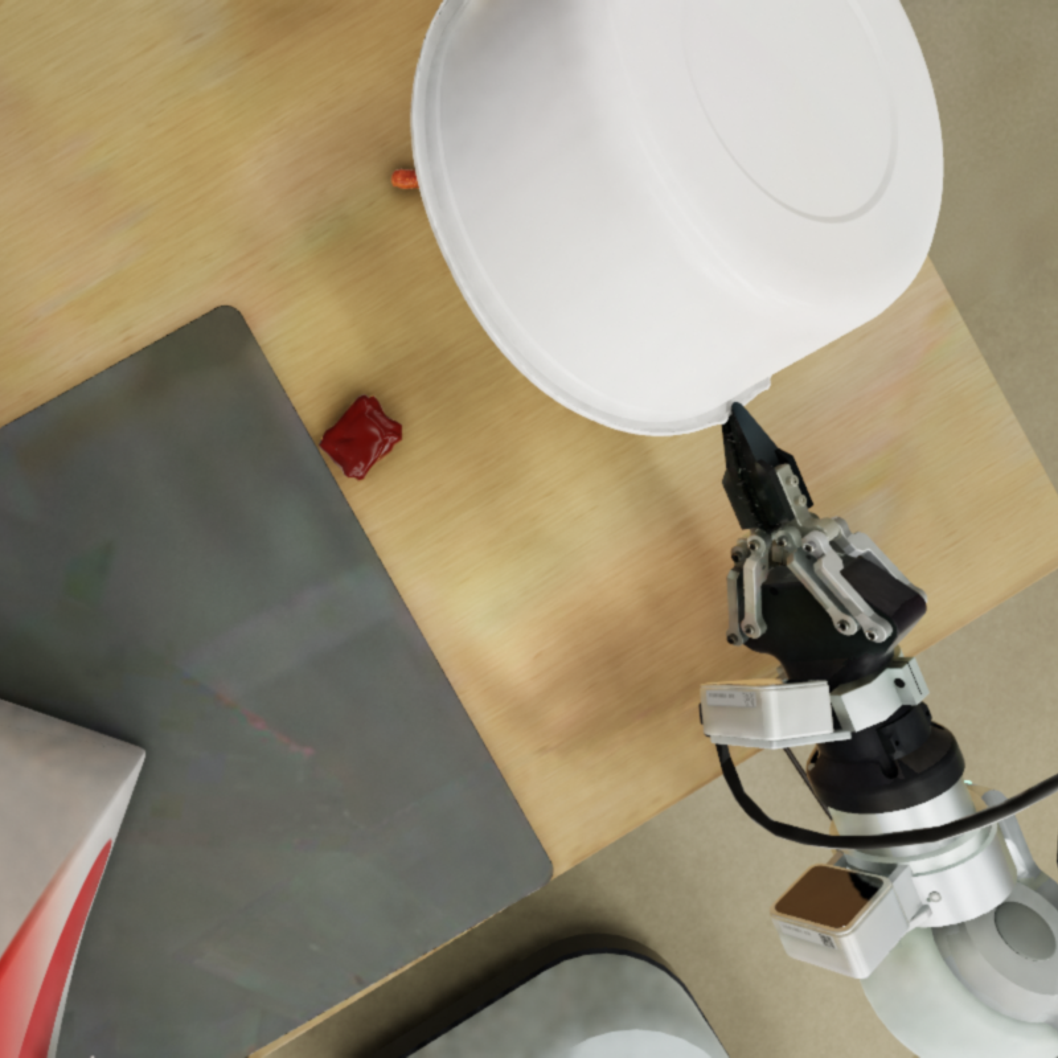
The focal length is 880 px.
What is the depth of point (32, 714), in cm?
50.9
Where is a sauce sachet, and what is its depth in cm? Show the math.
Location: (359, 430)
Endpoints: (334, 463), (384, 414)
Size in the image = √((384 - 334)² + (463 - 414)²) = 70 px
Real size ≈ 4.0 cm
Depth = focal length × real size / size in the image = 880 × 4.0 / 70 = 50.3 cm
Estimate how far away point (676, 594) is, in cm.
53.9
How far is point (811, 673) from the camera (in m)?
0.422
